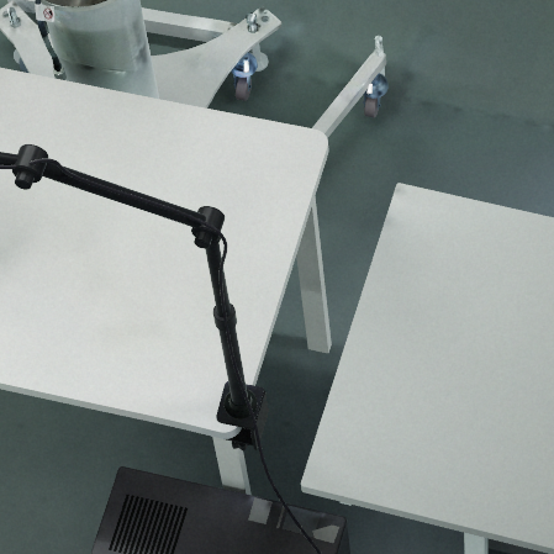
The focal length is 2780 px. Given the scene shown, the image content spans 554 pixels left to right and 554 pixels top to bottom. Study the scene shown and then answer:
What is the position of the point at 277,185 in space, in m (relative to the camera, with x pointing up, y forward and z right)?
(0.158, 4.801, 0.000)

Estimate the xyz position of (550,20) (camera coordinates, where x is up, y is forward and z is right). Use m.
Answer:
(0.537, 5.818, 0.573)

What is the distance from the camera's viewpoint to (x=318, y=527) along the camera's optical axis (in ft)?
15.91

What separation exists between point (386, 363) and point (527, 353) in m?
0.23

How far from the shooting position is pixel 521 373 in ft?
15.09

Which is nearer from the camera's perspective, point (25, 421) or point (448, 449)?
point (448, 449)

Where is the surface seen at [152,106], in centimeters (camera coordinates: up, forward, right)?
(30.0, 489.5, -21.9)

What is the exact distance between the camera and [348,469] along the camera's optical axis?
14.881ft

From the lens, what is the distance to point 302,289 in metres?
5.27

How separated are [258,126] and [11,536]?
1.02 metres

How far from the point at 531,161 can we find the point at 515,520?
1348 mm

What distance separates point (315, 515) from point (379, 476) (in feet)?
1.18

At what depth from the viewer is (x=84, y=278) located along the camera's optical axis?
15.550 ft

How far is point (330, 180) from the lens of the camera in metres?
5.67

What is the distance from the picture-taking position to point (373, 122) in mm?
5728

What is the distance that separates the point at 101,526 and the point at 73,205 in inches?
22.35

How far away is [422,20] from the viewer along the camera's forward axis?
229.90 inches

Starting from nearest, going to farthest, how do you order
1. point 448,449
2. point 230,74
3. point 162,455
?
point 448,449, point 162,455, point 230,74

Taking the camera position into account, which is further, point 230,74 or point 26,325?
point 230,74

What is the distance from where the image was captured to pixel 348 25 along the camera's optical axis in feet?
19.18

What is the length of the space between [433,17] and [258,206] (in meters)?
1.19

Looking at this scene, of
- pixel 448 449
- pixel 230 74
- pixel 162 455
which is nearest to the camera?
pixel 448 449

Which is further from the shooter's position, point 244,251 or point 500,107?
point 500,107
